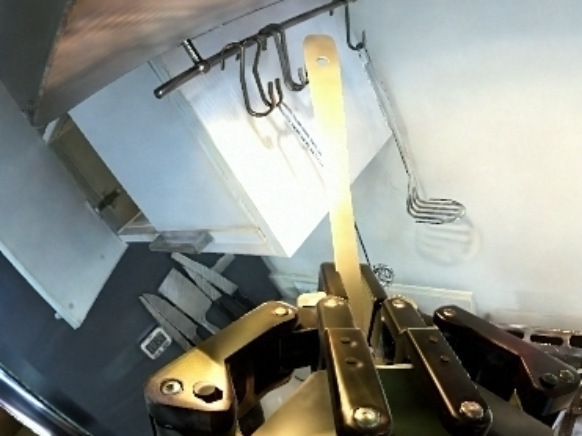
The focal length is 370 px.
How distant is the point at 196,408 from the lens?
7.1cm

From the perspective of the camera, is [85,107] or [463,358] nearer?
[463,358]

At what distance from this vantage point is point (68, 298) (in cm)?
61.7

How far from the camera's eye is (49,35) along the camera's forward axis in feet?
0.309

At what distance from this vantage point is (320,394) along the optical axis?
3.22 inches

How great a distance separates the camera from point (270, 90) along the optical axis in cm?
30.7

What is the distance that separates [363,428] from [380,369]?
0.101 feet

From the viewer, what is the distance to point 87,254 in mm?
723

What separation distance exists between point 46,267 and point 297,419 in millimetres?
710

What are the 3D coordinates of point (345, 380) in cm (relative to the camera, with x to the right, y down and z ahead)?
(1.3, 3.7, 7.8)

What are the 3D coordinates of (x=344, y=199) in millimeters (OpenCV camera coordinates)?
(25, -9, 175)

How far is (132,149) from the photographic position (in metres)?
0.483

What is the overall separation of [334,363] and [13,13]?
164 millimetres

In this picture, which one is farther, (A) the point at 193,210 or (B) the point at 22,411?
(B) the point at 22,411

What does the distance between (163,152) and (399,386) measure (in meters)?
0.420

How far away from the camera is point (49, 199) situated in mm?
680
